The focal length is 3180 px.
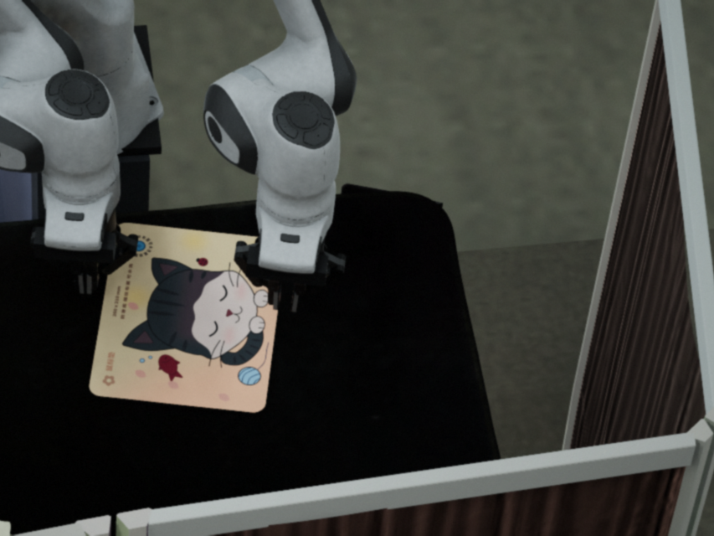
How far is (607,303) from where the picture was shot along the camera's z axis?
3.188 metres

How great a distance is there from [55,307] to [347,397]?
36.9cm

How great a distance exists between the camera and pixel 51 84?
349.9cm

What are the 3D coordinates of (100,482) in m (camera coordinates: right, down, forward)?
(-0.295, 0.247, 3.673)

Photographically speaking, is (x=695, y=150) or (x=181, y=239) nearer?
(x=695, y=150)

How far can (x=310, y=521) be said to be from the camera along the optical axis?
250.4cm

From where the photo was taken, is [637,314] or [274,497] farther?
[637,314]

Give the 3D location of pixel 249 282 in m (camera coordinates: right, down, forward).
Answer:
(-0.130, 0.018, 3.860)

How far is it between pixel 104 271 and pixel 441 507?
1258mm

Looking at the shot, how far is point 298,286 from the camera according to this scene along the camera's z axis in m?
3.708

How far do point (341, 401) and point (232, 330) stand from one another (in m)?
0.162

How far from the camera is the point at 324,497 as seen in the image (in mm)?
2486

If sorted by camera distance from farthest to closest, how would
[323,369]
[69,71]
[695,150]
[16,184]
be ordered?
[16,184]
[323,369]
[69,71]
[695,150]

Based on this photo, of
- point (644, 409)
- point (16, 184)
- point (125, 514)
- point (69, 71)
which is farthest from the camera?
point (16, 184)

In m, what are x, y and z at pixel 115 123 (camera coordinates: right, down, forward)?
(-0.267, -0.160, 3.532)

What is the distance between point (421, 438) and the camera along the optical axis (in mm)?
3742

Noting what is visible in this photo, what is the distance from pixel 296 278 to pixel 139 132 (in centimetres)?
47.6

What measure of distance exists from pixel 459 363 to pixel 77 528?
1.402 metres

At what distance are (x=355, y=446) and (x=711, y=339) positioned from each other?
3.837 ft

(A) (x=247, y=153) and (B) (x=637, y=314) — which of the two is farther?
(A) (x=247, y=153)

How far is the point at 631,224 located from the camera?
119.74 inches

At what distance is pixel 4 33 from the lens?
3589 millimetres

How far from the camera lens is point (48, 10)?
3.721 m
